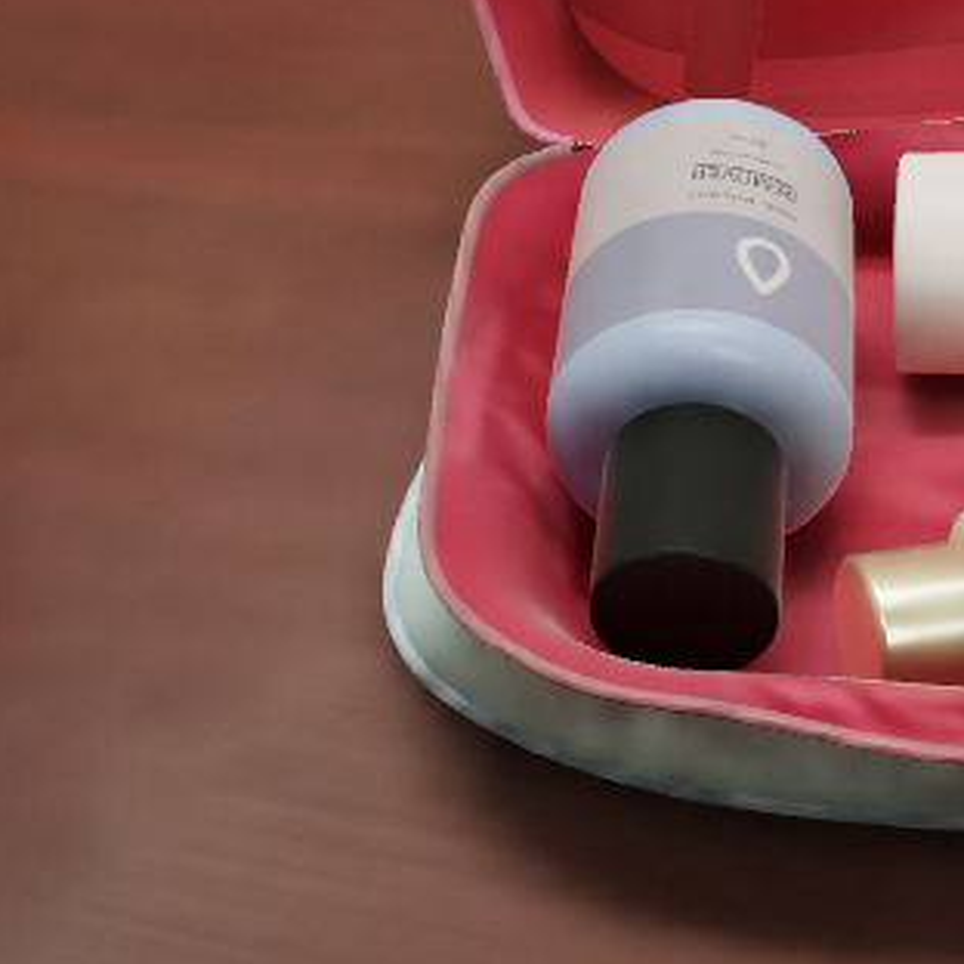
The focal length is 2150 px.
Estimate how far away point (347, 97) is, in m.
0.44
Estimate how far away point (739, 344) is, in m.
0.30
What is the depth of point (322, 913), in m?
0.29
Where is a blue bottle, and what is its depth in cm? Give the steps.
Position in the image: (743, 199)
Edges: (562, 300), (852, 323)
Span in the image = √((852 − 562)² + (323 − 300)²) = 291 px
Actual span ≈ 4.4 cm
Depth = focal length × actual span ÷ span in the image = 2150 × 4.4 ÷ 291 = 32.5 cm
